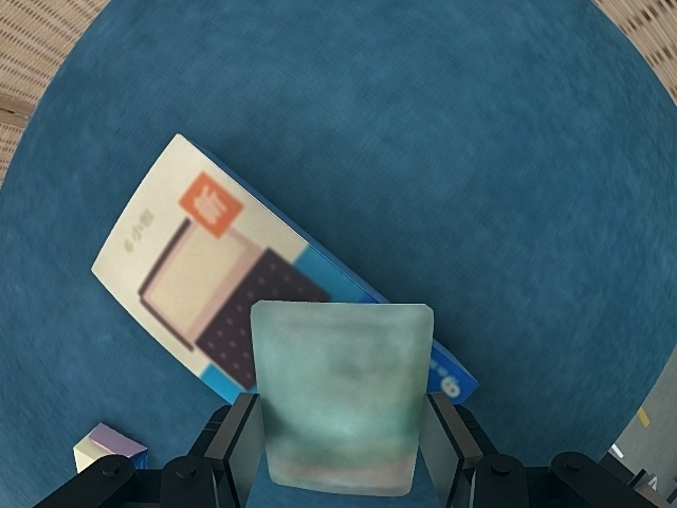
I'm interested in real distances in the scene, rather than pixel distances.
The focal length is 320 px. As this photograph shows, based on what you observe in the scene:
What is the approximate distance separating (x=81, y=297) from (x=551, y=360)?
0.380 meters

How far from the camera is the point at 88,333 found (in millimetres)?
197

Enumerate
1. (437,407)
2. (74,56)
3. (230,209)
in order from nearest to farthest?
(437,407) → (230,209) → (74,56)

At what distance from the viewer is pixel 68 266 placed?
193 millimetres

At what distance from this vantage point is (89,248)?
0.192 meters

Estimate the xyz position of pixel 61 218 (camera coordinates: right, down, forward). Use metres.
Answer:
(-0.227, -0.029, 0.189)

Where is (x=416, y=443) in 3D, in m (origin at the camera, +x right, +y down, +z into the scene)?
(0.028, 0.069, 0.098)

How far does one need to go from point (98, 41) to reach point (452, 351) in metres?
0.385

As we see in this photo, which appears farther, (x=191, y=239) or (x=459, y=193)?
(x=459, y=193)

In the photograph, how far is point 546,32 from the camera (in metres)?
0.182

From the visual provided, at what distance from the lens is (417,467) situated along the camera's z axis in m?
0.210

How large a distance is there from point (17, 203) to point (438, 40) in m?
0.390

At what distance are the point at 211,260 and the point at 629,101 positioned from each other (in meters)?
0.377

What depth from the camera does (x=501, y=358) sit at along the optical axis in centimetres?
20.3

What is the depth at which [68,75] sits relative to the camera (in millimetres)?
179

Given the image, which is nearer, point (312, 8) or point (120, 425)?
point (312, 8)

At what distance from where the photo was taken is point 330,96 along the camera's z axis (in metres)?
0.187
